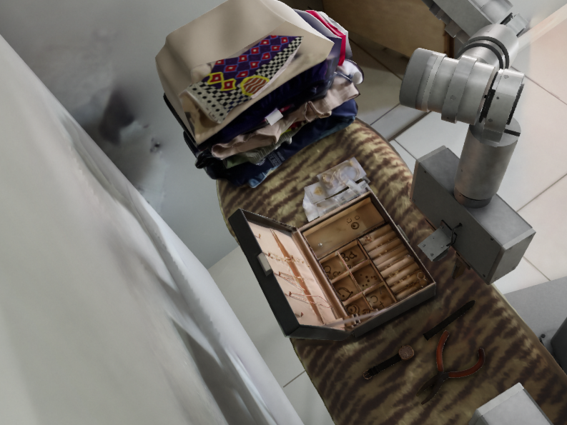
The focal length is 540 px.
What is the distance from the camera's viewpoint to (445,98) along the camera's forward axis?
19.71 inches

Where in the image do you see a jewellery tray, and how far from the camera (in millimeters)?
[383,259], 883 millimeters

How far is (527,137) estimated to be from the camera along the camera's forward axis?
192.2 cm

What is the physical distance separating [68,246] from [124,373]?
15.7 centimetres

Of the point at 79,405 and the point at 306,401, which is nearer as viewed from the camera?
the point at 79,405

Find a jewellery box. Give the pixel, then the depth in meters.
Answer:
(289, 300), 0.770 meters

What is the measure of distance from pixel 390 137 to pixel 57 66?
4.193 feet

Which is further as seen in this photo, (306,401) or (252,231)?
(306,401)

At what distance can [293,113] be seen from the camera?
100.7cm

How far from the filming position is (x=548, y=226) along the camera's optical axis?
1.75 metres

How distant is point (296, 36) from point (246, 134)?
0.647 feet

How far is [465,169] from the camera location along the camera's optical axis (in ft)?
1.86

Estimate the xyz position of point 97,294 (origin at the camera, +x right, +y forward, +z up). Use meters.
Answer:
(-0.182, 0.530, -0.080)

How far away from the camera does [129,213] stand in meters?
1.07

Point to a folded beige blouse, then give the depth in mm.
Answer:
[238, 144], 994 mm

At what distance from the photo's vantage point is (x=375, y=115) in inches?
83.32

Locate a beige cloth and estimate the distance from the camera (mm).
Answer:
[200, 78], 894 mm

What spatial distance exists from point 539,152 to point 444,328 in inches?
49.75

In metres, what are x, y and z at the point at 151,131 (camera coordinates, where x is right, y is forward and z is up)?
(-0.332, 1.371, 0.206)

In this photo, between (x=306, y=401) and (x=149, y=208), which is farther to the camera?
(x=306, y=401)

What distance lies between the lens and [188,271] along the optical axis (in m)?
1.38
